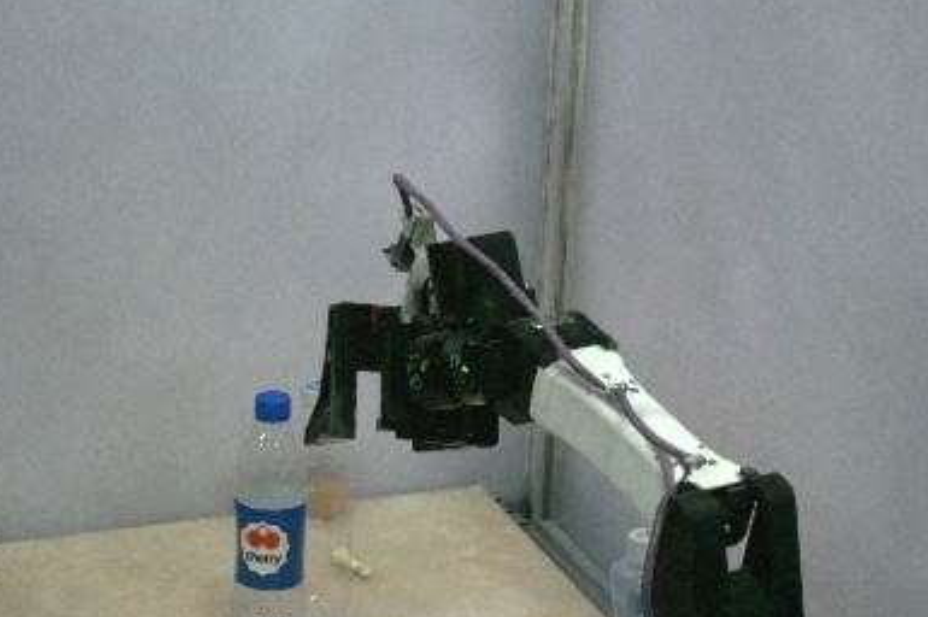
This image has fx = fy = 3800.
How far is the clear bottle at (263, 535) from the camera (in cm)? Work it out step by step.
Actual span: about 5.8 cm
Opposite edges: (236, 535), (305, 535)
Apparent span = 305 - 236 = 69 px
Distance from the camera = focal length * actual span / apparent span = 3800 * 5.8 / 69 = 319.4 cm
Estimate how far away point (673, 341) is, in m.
3.296
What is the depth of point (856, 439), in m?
2.986
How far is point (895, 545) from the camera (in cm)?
294.2
